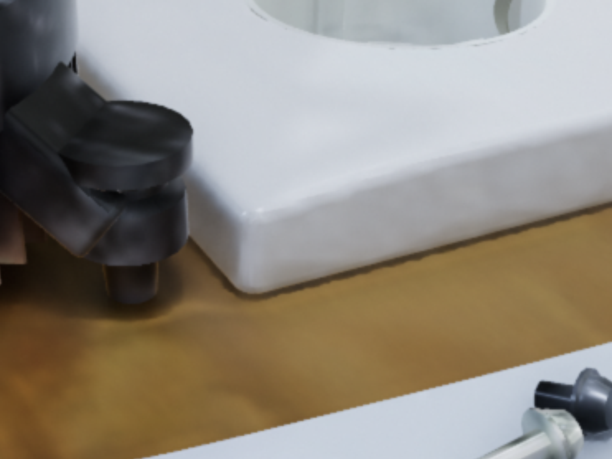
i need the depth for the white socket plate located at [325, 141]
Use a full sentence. The range from the camera to the white socket plate located at [325, 141] is 16.1 cm.
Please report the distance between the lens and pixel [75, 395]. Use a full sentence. The range from the camera to pixel [75, 395] is 14.1 cm.
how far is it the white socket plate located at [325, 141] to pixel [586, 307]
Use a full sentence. The Euclidean distance from the white socket plate located at [325, 141] to pixel [586, 307] measures 3.2 cm.
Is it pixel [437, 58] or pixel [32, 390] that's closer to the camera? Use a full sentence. Between pixel [32, 390] and pixel [437, 58], the nearer to the camera turns out to be pixel [32, 390].
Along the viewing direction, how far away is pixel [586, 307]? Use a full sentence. In camera coordinates, pixel [586, 307] has a depth of 15.5 cm.
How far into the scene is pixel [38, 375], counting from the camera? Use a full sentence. The z-distance from the camera to pixel [38, 375] is 14.3 cm.
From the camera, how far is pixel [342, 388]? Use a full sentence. Pixel [342, 388] has a depth from the camera of 14.3 cm.
